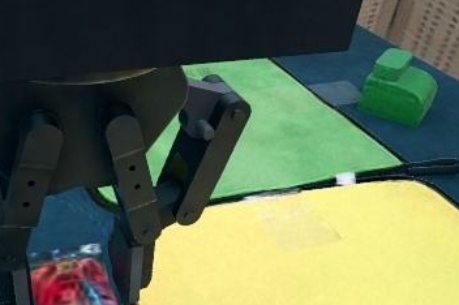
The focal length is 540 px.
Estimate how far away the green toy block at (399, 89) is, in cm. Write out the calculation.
True span: about 7.6 cm
Edge pixels: (390, 119), (412, 53)
Apparent span = sqrt((412 - 390)^2 + (119 - 53)^2) = 70 px
Depth = focal length * true span / apparent span = 540 * 7.6 / 70 = 58.6 cm
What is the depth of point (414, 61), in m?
0.70
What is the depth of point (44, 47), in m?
0.09
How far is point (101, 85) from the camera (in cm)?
17.6
